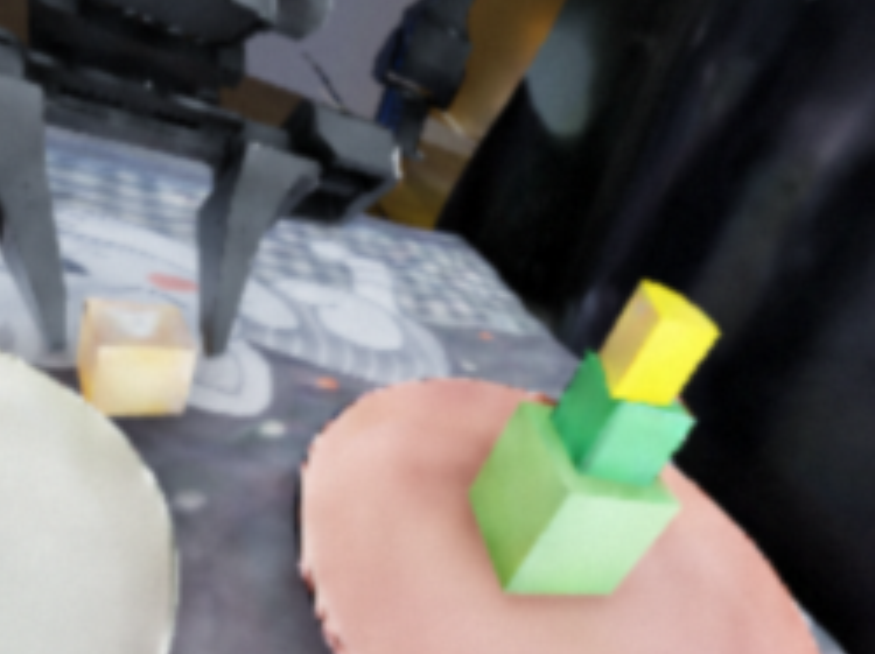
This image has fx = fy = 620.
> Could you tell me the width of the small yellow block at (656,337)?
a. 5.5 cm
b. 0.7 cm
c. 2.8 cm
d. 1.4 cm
c
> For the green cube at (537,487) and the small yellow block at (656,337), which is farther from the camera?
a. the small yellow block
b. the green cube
b
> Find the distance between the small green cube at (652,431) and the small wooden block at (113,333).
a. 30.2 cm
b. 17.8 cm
b
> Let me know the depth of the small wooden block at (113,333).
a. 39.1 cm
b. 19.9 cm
b
